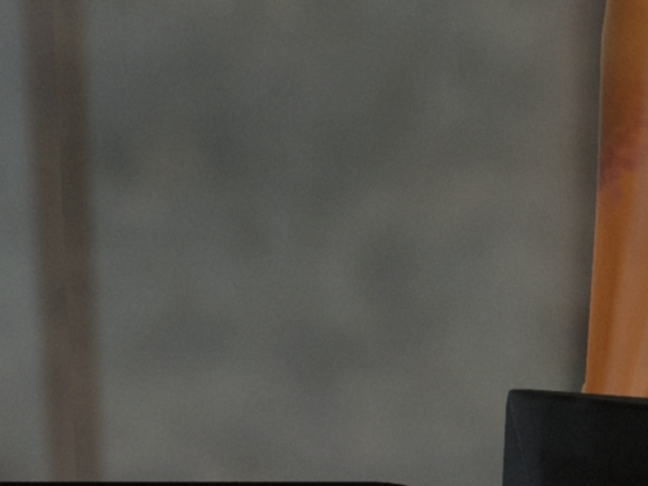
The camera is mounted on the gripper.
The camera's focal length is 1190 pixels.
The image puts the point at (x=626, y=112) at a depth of 19.8 centimetres.
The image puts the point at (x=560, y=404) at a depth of 11.0 centimetres.
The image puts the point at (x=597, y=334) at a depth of 22.2 centimetres.
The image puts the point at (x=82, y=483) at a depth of 5.2 centimetres.
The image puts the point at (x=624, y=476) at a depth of 9.4 centimetres.
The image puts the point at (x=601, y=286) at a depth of 21.7 centimetres.
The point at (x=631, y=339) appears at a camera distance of 21.6 centimetres.
